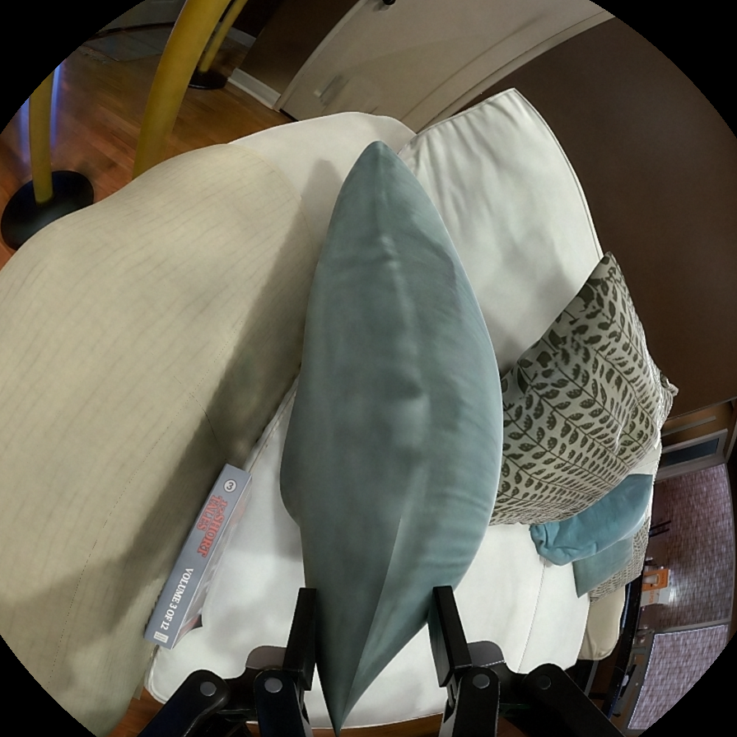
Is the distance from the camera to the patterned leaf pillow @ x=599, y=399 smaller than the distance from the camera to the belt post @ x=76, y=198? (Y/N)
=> Y
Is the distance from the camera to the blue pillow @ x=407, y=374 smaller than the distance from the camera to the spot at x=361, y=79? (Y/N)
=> Y
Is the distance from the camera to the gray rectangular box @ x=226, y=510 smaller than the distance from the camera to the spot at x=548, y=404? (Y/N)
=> Y
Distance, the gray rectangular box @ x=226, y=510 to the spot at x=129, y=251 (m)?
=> It's about 0.198 metres.
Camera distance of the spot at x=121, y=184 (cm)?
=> Approximately 67.9 centimetres.
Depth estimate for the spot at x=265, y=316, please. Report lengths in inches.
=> Roughly 8.5 inches.
